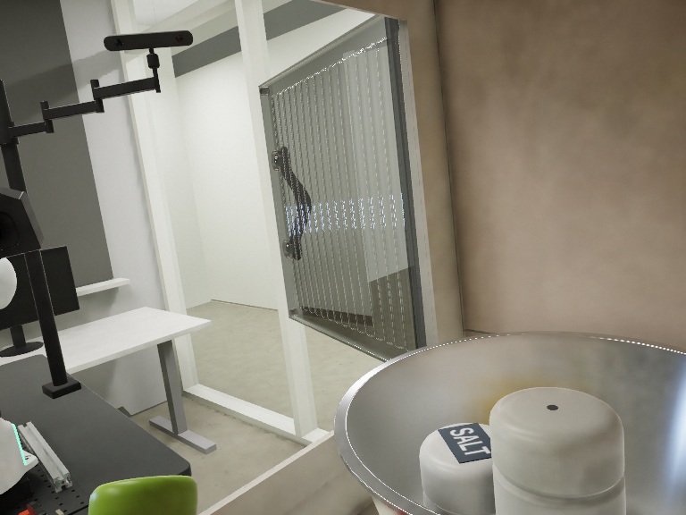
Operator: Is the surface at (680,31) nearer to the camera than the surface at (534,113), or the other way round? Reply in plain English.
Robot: The surface at (680,31), it seems.
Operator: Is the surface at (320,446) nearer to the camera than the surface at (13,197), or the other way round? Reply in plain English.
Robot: The surface at (320,446), it seems.
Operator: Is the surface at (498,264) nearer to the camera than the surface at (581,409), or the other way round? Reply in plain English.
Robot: The surface at (581,409), it seems.
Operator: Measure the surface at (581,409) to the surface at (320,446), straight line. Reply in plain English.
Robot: roughly 4.9 in
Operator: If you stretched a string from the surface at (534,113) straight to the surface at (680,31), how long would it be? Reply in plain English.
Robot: Best guess: 2.7 in.
